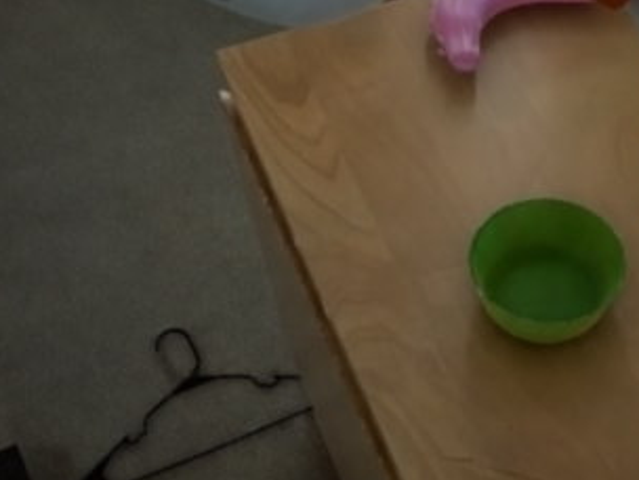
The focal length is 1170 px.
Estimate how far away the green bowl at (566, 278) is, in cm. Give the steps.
True size ~ 11.8 cm
Edges: (517, 202), (582, 332)
Size in pixels = sqrt((582 - 517)**2 + (332 - 202)**2) = 145 px
Depth = focal length * true size / size in pixels = 1170 * 11.8 / 145 = 95.2 cm
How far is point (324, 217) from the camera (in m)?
0.973
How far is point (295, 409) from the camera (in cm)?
176.9
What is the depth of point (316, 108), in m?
1.032
